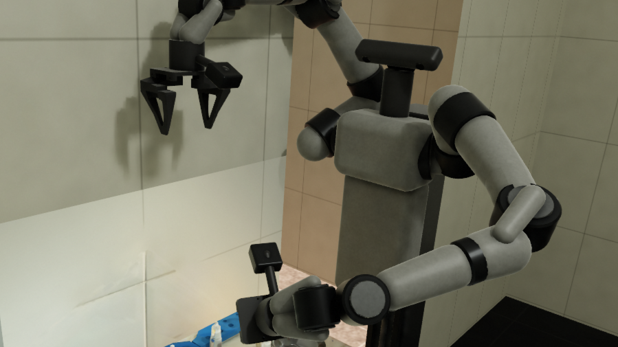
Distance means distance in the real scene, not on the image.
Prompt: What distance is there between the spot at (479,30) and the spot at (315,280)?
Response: 59.6 in

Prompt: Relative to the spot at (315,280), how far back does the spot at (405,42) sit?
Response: 71.0 in

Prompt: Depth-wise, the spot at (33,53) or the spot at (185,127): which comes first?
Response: the spot at (33,53)

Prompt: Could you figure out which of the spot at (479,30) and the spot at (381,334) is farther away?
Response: the spot at (479,30)

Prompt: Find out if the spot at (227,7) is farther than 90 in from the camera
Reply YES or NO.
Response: NO

